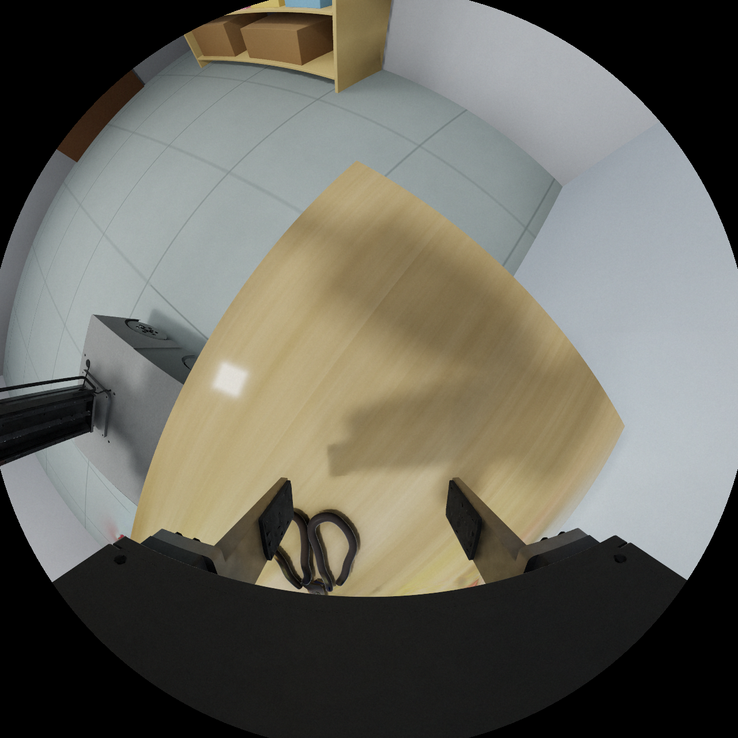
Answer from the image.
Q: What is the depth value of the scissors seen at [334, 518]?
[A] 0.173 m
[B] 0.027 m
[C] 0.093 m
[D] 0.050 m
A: [A]
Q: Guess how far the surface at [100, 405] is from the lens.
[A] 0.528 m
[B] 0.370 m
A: [A]
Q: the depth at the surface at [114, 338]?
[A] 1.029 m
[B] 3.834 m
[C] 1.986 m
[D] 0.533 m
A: [D]
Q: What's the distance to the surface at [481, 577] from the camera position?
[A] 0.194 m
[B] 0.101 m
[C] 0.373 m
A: [A]
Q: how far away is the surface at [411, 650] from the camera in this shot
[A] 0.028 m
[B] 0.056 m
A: [A]
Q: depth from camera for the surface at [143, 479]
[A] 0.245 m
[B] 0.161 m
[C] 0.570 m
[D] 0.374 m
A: [C]
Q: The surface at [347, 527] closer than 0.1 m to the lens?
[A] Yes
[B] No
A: [B]
